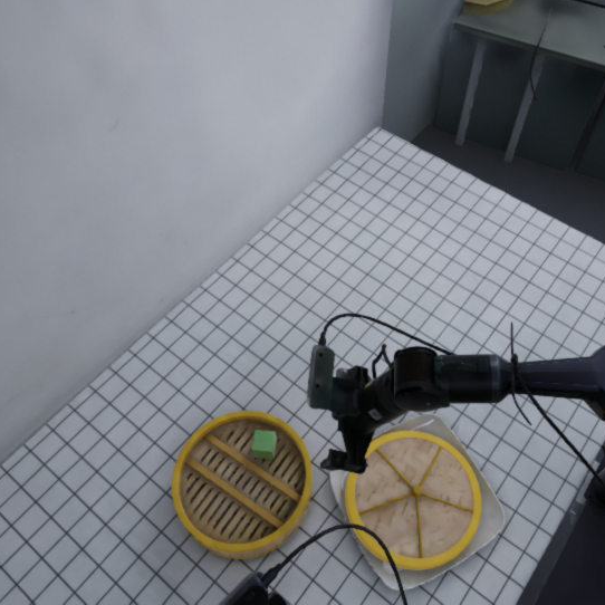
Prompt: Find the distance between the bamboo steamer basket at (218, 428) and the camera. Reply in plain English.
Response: The distance from the camera to the bamboo steamer basket at (218, 428) is 1041 millimetres.

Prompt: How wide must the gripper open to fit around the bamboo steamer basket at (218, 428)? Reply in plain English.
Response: The breadth of the bamboo steamer basket at (218, 428) is about 221 millimetres.

